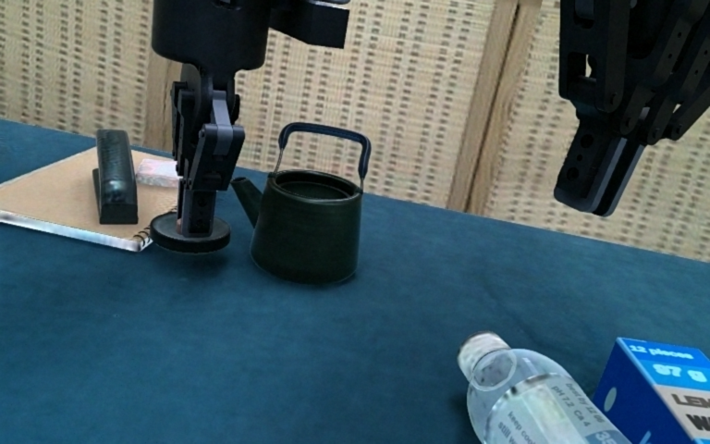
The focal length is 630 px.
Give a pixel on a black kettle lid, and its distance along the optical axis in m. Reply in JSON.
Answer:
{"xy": [168, 226], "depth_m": 0.468}

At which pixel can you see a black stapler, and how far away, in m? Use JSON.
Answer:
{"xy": [107, 181], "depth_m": 0.497}

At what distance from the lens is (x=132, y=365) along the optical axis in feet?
1.161

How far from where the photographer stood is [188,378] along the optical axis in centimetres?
35.1

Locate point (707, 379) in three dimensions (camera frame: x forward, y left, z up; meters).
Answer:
(0.351, -0.198, -0.088)

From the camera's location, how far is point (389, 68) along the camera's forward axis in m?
0.881

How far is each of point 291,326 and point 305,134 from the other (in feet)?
1.797

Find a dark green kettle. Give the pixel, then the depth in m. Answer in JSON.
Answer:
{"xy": [321, 209], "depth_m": 0.461}

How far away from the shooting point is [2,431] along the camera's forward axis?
0.959 ft

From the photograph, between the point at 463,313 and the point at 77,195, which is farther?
the point at 77,195

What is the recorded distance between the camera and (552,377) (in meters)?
0.309

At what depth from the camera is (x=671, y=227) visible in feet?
3.004

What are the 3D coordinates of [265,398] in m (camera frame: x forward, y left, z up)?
(0.347, 0.049, -0.098)

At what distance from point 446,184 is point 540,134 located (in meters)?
0.149

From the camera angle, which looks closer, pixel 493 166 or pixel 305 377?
pixel 305 377

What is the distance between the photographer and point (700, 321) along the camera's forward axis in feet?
1.778

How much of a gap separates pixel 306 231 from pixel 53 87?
66.1 centimetres

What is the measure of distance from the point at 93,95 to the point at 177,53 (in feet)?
2.053

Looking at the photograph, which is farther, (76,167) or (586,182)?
(76,167)

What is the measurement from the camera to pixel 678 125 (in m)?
0.298
